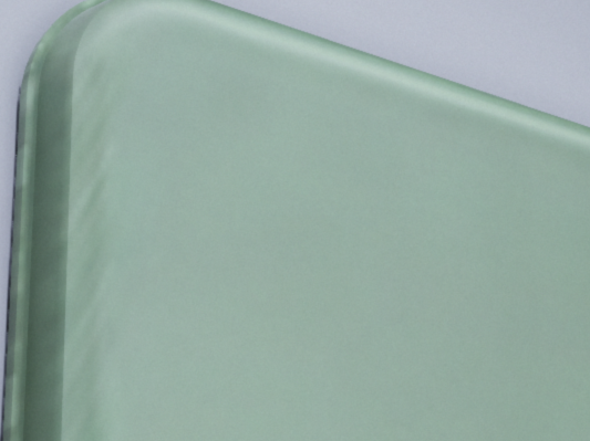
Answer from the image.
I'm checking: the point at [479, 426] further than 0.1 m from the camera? yes
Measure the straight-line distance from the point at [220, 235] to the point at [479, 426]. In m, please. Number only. 0.078
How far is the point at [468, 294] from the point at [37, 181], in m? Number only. 0.110
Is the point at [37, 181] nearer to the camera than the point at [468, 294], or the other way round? point at [37, 181]
